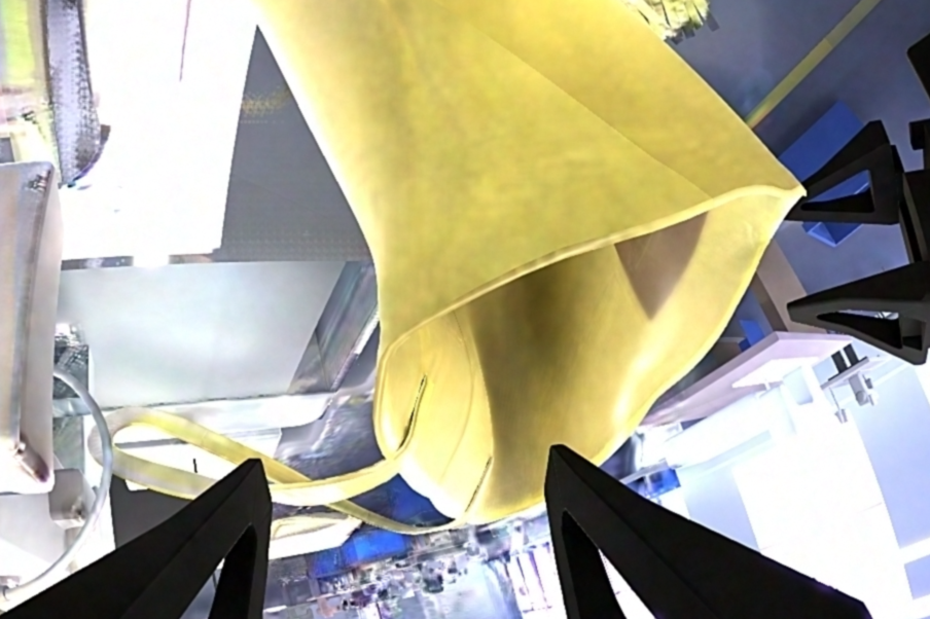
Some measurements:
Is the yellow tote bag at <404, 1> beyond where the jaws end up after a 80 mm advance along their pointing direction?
No.

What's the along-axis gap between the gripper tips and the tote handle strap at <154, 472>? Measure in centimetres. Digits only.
9.2

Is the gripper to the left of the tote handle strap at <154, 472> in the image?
No.

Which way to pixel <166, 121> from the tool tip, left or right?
left

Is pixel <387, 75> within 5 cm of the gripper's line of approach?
No.

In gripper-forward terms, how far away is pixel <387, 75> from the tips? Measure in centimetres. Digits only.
4.5

